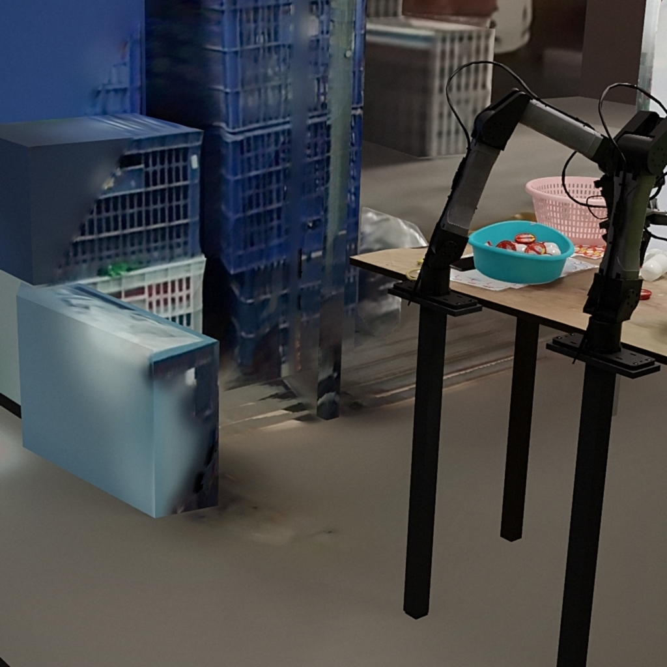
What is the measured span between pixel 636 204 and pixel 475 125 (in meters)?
0.474

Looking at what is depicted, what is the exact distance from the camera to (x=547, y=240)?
3101 mm

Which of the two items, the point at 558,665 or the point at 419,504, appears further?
the point at 419,504

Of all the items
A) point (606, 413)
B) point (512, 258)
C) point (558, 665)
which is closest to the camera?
point (606, 413)

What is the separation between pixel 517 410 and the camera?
3.322 meters

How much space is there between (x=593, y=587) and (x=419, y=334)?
0.642 meters

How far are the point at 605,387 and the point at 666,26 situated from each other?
101.4 cm

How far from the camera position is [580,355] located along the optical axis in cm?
247.5

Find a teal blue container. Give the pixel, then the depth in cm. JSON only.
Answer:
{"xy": [503, 262], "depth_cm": 291.8}

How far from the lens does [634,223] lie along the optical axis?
7.899 feet

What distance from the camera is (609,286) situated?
2.434m

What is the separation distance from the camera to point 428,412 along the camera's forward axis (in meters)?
2.873

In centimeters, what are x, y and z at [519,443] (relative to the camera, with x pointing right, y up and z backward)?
(47.2, -28.0, -333.9)

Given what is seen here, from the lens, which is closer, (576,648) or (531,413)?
(576,648)

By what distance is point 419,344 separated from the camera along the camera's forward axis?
2854 mm

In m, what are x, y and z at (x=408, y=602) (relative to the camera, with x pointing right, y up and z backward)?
(0.173, -0.619, -3.034)

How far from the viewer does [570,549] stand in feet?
8.554

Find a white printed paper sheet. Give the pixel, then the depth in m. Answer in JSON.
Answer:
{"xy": [489, 283], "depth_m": 2.951}

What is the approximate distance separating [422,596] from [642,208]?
109.3 centimetres
